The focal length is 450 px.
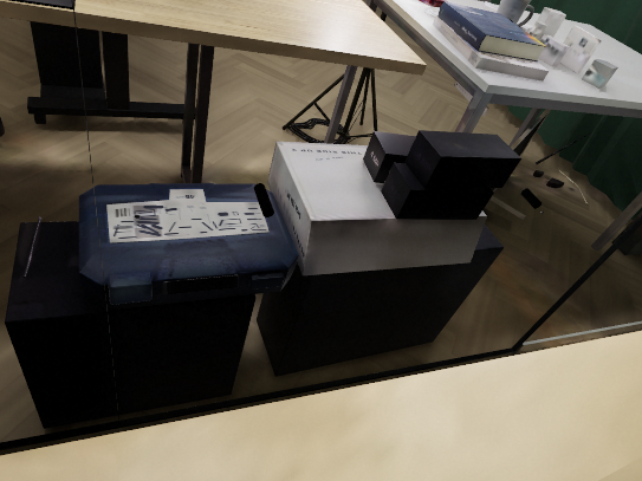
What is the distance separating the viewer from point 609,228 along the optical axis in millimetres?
2010

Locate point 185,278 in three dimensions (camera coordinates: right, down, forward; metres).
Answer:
(-0.234, 0.065, 0.769)

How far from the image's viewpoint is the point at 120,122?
6.030ft

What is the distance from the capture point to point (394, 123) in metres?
2.49

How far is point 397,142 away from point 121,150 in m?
1.19

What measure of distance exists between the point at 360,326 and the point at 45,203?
1.06m

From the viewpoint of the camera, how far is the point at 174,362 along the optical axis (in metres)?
0.94

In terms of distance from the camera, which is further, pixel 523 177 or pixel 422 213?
pixel 523 177

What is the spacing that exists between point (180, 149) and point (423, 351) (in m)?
1.21

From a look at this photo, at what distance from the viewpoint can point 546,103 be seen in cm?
128.0

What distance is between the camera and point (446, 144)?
85.8cm

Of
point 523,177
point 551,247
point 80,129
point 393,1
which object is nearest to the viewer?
point 393,1

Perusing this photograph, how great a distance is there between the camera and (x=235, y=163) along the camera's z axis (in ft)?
6.04

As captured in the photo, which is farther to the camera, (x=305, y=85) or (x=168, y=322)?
(x=305, y=85)

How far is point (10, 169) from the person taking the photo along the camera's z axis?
4.884 ft

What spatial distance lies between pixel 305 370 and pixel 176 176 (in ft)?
2.95

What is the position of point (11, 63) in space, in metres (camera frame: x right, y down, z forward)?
(-1.334, -0.763, 1.942)
